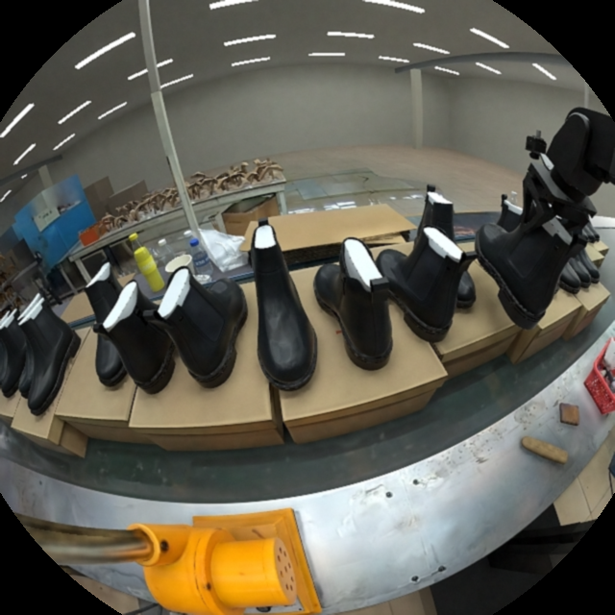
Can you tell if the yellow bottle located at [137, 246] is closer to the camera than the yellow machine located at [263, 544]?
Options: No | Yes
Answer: No
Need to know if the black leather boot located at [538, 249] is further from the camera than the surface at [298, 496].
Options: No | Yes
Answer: No
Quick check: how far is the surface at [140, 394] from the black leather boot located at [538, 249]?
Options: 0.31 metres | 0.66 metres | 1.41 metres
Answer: 0.66 metres
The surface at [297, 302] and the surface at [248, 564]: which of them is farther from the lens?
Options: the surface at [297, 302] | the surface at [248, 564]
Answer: the surface at [297, 302]
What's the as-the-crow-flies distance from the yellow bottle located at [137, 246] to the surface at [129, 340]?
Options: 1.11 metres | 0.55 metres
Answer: 0.55 metres
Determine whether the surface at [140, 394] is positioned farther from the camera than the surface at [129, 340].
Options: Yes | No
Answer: Yes
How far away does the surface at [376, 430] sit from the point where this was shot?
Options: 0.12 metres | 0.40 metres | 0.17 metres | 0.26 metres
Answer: 0.40 metres
